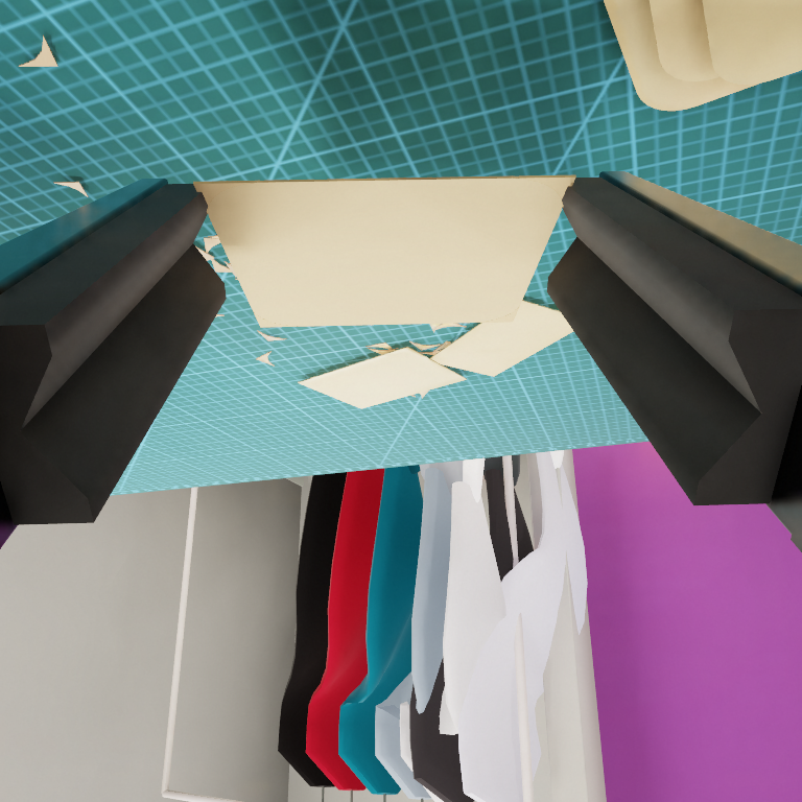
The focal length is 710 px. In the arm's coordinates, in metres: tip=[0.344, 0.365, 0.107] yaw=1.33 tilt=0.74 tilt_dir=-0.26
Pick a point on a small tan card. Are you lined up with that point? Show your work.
Small tan card: pixel (400, 363)
Going straight down, the gripper lands at: (386, 69)
Error right in the image ≈ 0.005 m
Error up in the image ≈ -0.138 m
Image right, in the arm's axes = (cos(yaw), sin(yaw)) = (cos(1.33), sin(1.33)) = (0.238, 0.971)
Image up, in the arm's axes = (-sin(yaw), cos(yaw)) = (-0.971, 0.238)
Move = error right * image right + error up * image up = 0.005 * (0.238, 0.971) + (-0.138) * (-0.971, 0.238) = (0.135, -0.028) m
Target = tip + move = (0.344, 0.365) + (0.135, -0.028) = (0.479, 0.337) m
Length of the move = sqrt(0.135^2 + (-0.028)^2) = 0.138 m
Lined up (within 0.02 m)? 0.138 >= 0.02, so no
